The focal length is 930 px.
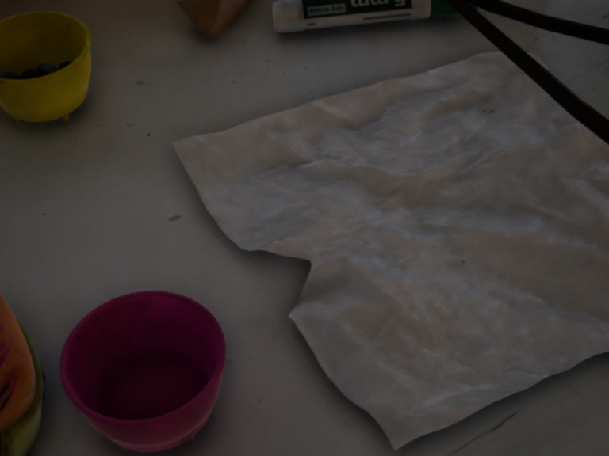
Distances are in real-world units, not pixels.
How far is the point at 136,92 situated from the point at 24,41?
0.214 ft

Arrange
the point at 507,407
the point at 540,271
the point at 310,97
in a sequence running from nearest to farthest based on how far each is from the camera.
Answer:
the point at 507,407 < the point at 540,271 < the point at 310,97

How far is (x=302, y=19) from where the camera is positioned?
527 millimetres

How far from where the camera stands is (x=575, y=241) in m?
0.41

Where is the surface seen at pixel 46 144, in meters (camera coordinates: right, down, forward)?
(-0.132, -0.043, 0.478)

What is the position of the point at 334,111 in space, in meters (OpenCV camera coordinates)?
(0.015, -0.060, 0.477)

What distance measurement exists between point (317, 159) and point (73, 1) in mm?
210

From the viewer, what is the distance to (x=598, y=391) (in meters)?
0.37

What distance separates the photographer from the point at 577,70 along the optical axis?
50.9 cm

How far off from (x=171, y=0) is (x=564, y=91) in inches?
15.15

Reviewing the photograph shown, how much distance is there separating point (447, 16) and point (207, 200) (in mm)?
202

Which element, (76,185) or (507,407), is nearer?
(507,407)

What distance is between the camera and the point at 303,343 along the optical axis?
0.39 meters

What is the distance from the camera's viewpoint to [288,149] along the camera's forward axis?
45.9cm

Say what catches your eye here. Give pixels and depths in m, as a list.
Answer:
- magenta small bowl (155,341): 0.375 m

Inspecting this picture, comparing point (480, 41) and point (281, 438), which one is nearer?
point (281, 438)

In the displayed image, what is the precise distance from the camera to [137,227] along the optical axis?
0.44 metres

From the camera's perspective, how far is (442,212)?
434 millimetres
